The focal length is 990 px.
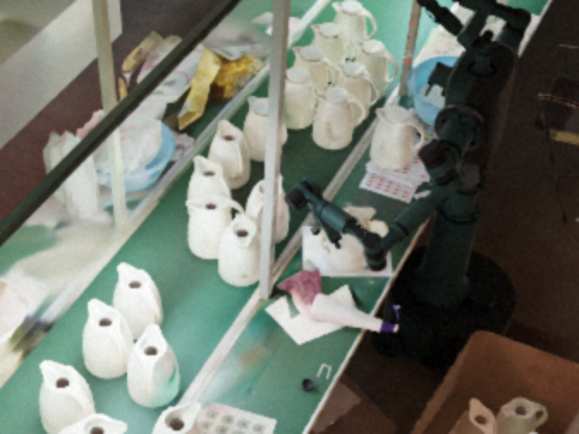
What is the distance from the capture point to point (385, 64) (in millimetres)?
3861

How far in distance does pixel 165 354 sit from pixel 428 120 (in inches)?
61.00

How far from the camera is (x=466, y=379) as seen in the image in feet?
12.403

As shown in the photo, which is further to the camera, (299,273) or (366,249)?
(299,273)

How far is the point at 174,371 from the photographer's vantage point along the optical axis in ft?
9.328

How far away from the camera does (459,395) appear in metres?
3.841

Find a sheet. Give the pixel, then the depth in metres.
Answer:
[301,328], 3.117 metres

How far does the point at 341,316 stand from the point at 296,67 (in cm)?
108.8

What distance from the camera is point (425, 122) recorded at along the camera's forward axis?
12.653 ft

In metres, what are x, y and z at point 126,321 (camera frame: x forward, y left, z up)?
(2.997, 0.493, -0.317)

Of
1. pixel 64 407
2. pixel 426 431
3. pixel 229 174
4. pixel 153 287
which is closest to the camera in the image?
pixel 64 407

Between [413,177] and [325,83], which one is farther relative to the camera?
[325,83]

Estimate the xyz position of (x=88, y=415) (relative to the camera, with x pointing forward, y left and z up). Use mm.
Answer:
(2698, 547, -542)

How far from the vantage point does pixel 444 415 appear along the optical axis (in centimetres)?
377.1

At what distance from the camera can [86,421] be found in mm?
2618

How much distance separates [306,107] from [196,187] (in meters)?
0.638

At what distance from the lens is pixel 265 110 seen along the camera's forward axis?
11.585ft

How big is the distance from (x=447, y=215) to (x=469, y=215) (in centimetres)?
8.0
